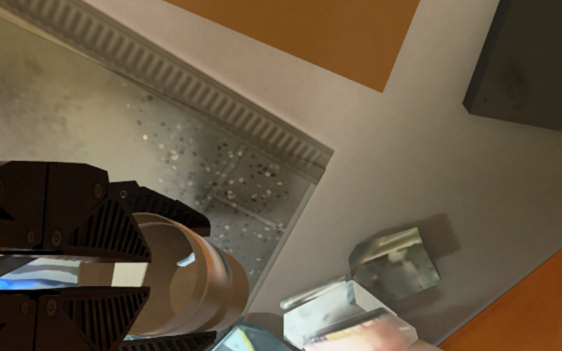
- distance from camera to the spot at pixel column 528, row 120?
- The camera is 31.2 centimetres from the spot at pixel column 528, row 120.
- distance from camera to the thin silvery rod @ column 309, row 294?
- The camera is 41.4 centimetres from the thin silvery rod @ column 309, row 294.
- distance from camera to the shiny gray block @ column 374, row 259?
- The camera is 36.8 centimetres from the shiny gray block @ column 374, row 259.
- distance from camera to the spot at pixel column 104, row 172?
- The camera is 16.9 centimetres from the spot at pixel column 104, row 172.
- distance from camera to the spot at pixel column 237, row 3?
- The camera is 29.2 centimetres from the spot at pixel column 237, row 3.
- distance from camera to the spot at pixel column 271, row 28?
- The camera is 29.9 centimetres from the spot at pixel column 271, row 28.
